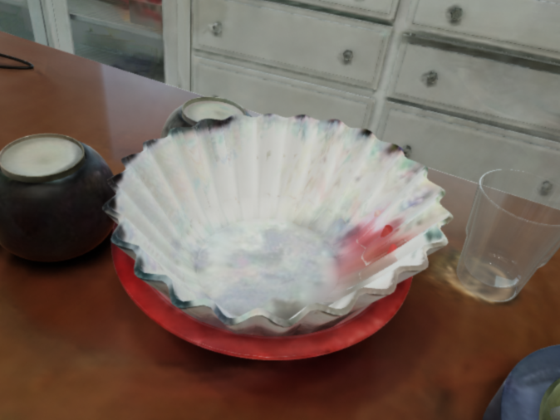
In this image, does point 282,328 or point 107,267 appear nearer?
point 282,328

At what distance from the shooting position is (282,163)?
277mm

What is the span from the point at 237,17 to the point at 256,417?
1476mm

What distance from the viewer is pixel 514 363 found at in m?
0.238

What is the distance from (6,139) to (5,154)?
132mm

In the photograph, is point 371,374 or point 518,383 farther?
point 371,374

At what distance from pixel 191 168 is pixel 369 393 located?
0.483 ft

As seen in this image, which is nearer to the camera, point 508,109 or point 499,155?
point 508,109

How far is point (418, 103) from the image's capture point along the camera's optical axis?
4.772 feet

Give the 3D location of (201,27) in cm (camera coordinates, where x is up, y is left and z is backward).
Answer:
(60.3, 26.0, -154.6)

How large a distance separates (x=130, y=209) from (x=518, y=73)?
1.391m

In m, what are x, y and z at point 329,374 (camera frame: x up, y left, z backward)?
(-0.078, -0.023, -0.220)

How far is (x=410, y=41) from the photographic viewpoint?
4.476ft

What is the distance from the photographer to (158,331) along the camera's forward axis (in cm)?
22.9

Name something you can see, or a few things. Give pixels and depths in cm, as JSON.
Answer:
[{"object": "drawer", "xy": [260, 32], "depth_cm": 149.5}, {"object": "clear drinking glass", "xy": [540, 220], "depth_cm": 26.6}]

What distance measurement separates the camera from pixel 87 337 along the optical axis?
22.1 centimetres

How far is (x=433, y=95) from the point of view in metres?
1.423

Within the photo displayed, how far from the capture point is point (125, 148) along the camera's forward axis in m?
0.356
